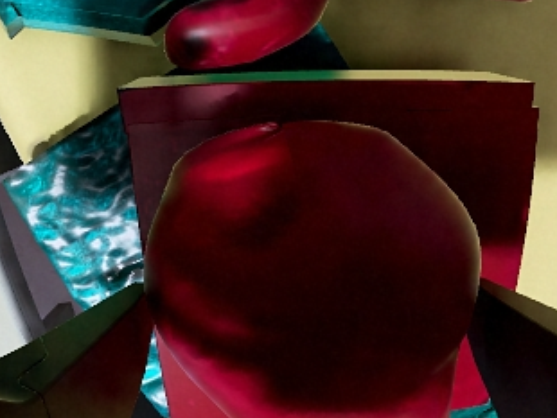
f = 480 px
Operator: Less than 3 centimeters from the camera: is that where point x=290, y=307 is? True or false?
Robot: false
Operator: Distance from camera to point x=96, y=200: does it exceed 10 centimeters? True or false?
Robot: true
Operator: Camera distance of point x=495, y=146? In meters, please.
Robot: Roughly 0.124 meters from the viewpoint.
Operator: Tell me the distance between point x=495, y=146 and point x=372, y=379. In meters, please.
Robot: approx 0.076 meters
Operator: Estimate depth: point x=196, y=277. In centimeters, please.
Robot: It's roughly 8.4 centimeters from the lens.
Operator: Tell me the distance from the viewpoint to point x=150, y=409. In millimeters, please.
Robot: Estimated at 542 millimeters.
